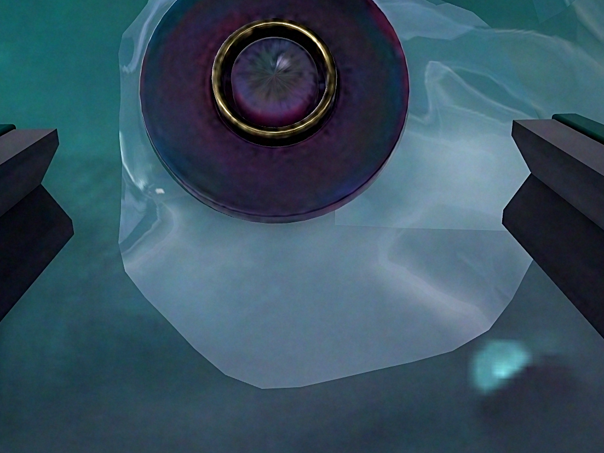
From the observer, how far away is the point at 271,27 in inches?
5.20

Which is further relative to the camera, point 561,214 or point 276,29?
point 276,29

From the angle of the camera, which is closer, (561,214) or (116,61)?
(561,214)

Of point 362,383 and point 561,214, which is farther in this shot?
point 362,383

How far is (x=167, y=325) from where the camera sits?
14.3cm

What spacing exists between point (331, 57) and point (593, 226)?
0.063 metres

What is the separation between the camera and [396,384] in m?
0.141

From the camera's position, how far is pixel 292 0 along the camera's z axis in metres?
0.137

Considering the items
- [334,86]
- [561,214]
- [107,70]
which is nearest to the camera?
[561,214]

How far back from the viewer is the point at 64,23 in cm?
15.5

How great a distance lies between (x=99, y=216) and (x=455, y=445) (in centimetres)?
9.6

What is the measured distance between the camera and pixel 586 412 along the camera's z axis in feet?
0.461

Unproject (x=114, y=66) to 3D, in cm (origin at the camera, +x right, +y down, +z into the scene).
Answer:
(-4.5, -3.8, 15.4)

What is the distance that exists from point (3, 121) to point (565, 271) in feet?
0.418

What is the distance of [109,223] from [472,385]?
91 millimetres

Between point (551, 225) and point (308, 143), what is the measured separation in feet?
0.169

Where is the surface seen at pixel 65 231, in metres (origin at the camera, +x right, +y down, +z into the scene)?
(-0.043, 0.001, 0.116)

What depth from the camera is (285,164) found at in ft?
0.429

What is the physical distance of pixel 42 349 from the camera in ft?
0.467

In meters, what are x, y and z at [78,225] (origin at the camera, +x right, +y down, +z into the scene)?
(-0.051, 0.000, 0.147)

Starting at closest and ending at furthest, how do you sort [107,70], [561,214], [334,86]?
[561,214]
[334,86]
[107,70]

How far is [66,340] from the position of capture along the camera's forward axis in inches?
5.62
